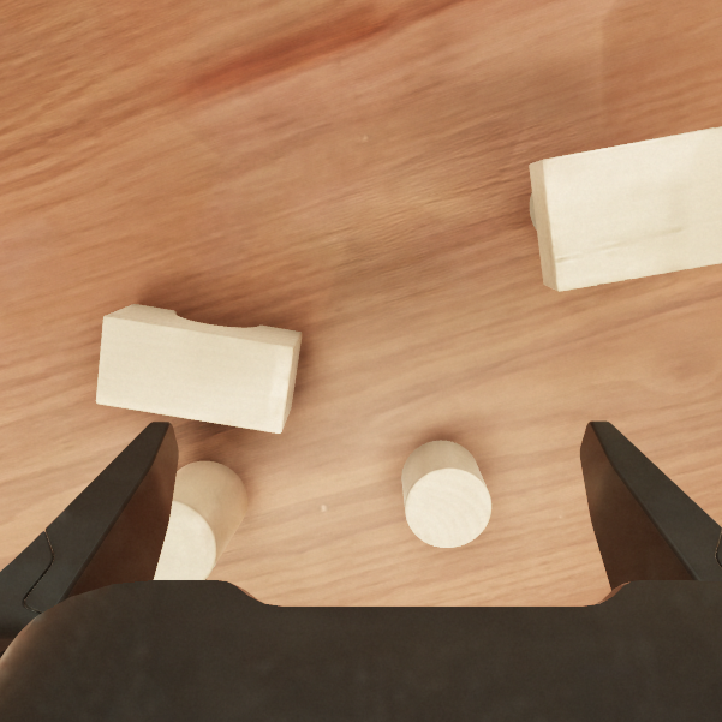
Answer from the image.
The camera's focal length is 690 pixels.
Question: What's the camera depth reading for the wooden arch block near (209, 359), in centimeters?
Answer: Approximately 22.1 cm.

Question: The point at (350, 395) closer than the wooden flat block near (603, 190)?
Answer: no

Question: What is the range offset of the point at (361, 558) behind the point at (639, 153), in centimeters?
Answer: Roughly 11.8 cm.

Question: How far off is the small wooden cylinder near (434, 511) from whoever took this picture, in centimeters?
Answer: Depth: 23.0 cm.

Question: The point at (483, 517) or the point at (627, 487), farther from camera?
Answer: The point at (483, 517) is deeper.

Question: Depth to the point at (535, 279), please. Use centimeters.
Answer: Roughly 24.3 cm.

